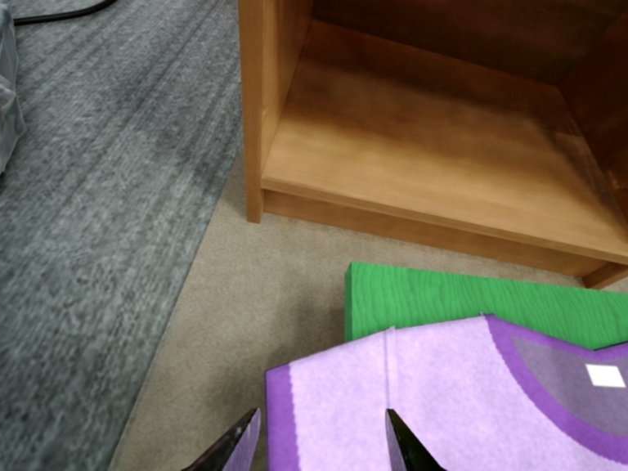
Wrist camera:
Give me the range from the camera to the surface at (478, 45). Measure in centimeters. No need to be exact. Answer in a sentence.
The z-distance from the camera to the surface at (478, 45) is 43 centimeters.
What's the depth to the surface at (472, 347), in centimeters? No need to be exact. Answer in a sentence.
The z-distance from the camera to the surface at (472, 347) is 19 centimeters.
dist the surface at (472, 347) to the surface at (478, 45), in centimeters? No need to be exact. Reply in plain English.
Straight-line distance, the surface at (472, 347) to the surface at (478, 45): 43 centimeters.
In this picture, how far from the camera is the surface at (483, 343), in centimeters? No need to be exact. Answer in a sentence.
The range from the camera to the surface at (483, 343) is 20 centimeters.
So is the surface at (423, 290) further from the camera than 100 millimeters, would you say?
Yep.
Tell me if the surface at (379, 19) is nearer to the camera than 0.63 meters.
Yep.
